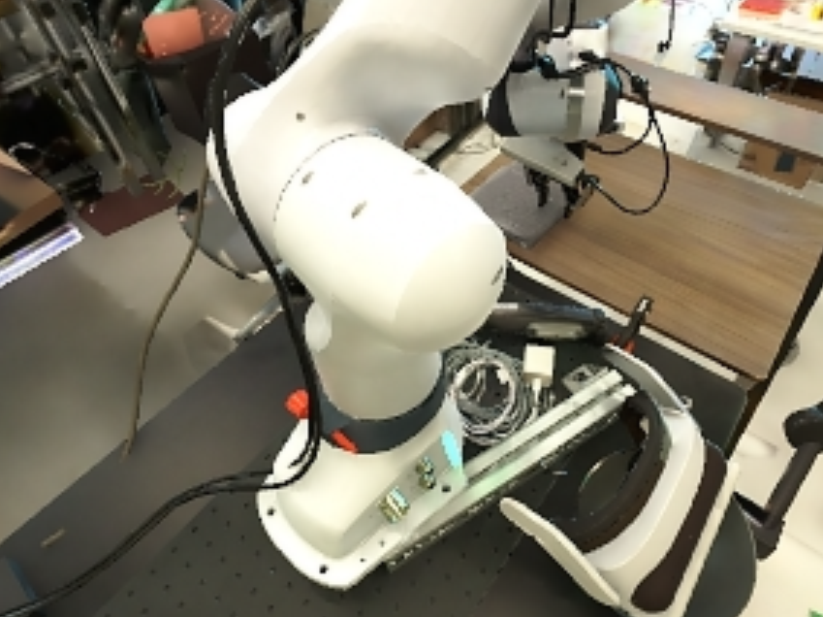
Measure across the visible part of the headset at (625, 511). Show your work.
Actual size ≈ 19.7 cm
Edges: (578, 583), (691, 413)
Size in pixels = √((691 − 578)² + (583 − 413)²) = 204 px
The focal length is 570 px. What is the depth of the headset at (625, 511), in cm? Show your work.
Distance from the camera = focal length × actual size / size in pixels = 570 × 19.7 / 204 = 55.0 cm
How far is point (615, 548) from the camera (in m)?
0.50
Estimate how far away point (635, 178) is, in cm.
116.1
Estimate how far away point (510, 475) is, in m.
0.61
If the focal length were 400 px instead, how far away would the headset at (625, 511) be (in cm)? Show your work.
Distance from the camera = focal length × actual size / size in pixels = 400 × 19.7 / 204 = 38.6 cm
